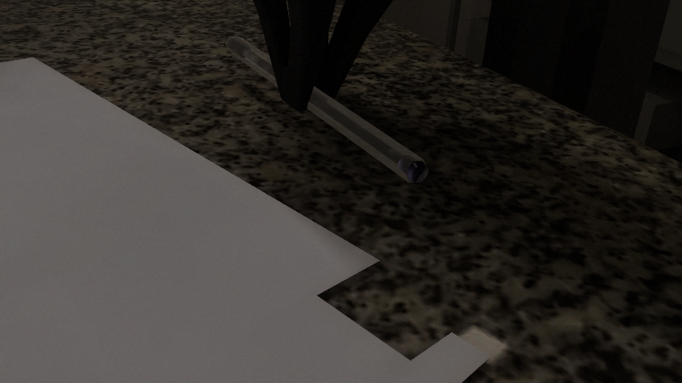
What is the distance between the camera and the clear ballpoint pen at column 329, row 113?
245 mm
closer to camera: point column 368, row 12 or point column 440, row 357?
point column 440, row 357
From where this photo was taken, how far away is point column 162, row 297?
175 mm
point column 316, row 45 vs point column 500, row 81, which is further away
point column 500, row 81
